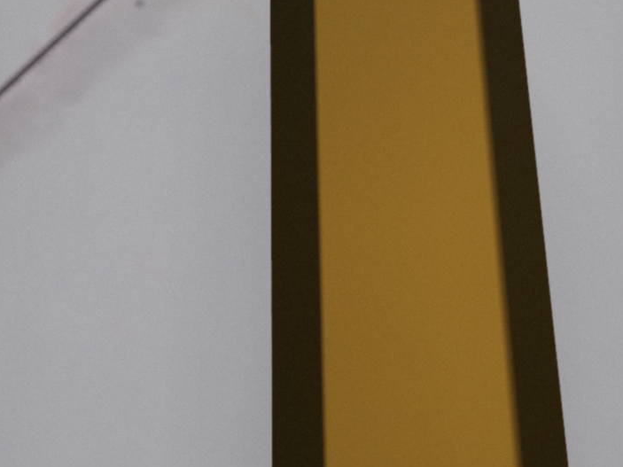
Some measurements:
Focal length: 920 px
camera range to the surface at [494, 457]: 150 millimeters
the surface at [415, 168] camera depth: 170 millimeters
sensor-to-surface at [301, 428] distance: 154 millimeters
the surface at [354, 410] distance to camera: 155 millimeters
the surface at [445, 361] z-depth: 157 millimeters
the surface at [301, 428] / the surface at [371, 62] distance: 71 millimeters
